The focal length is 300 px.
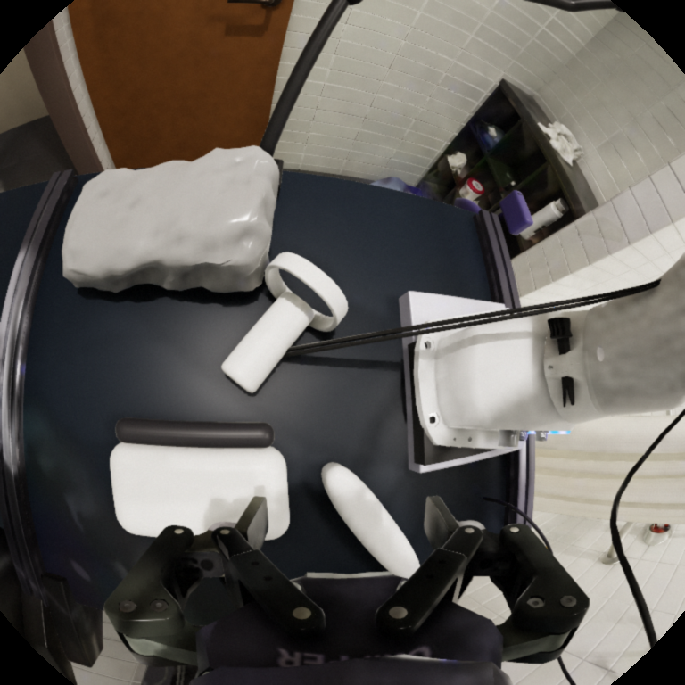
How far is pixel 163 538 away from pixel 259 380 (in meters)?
0.193

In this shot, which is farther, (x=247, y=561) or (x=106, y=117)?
(x=106, y=117)

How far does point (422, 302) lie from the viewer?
1.133 ft

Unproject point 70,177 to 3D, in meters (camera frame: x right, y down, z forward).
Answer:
(-0.379, -0.230, 0.249)

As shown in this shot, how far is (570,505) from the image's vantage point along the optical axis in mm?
691

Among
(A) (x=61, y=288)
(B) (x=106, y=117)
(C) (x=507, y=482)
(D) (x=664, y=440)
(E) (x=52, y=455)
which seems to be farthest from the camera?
(B) (x=106, y=117)

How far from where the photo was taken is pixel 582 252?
0.650m

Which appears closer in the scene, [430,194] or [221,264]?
[221,264]

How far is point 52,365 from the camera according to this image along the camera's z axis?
227 mm

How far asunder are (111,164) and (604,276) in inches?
86.03

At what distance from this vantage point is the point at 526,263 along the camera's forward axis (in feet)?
2.860

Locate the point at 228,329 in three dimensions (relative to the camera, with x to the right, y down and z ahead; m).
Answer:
(-0.120, -0.014, 0.301)

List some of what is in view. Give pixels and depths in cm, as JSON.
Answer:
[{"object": "white cloth", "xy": [564, 137], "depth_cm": 72.4}, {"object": "elongated white bar", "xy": [395, 545], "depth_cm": 26.4}, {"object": "white bottle", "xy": [548, 216], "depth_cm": 79.5}, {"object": "white handle", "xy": [262, 360], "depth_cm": 27.3}]

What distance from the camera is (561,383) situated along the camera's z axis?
21.3cm

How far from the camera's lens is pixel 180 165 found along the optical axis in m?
0.239

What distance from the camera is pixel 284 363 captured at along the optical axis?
31.2cm

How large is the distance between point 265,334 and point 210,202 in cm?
13.3

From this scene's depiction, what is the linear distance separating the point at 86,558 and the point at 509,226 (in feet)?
2.588
